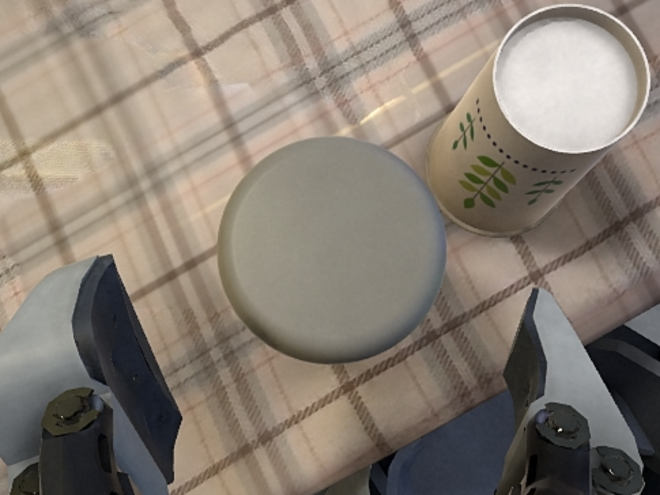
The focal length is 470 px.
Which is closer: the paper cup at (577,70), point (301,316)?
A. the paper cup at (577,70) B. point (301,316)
B.
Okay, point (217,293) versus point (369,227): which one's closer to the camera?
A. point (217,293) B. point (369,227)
B.
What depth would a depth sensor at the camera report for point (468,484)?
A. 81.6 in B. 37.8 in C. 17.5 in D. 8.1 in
C.
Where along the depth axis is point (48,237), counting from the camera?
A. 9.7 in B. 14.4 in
A.
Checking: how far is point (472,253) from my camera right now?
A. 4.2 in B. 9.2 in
B.
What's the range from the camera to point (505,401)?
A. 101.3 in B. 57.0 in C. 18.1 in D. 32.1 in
C.
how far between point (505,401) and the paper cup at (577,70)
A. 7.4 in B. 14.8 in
B.
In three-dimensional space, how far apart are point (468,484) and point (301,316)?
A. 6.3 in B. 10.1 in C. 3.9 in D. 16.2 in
D.
